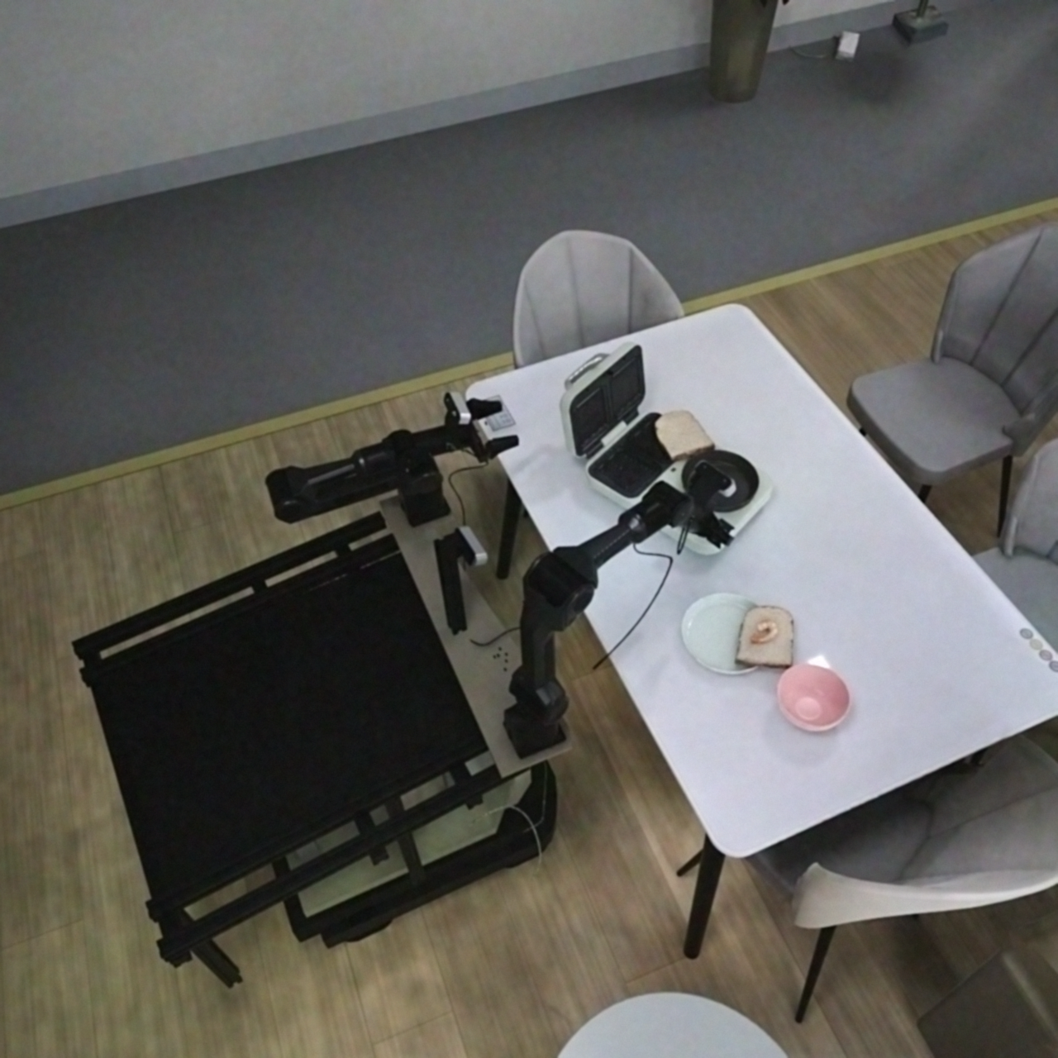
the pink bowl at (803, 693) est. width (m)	0.13
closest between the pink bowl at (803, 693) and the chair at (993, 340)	pink bowl
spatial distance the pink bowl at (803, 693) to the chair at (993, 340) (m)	1.43
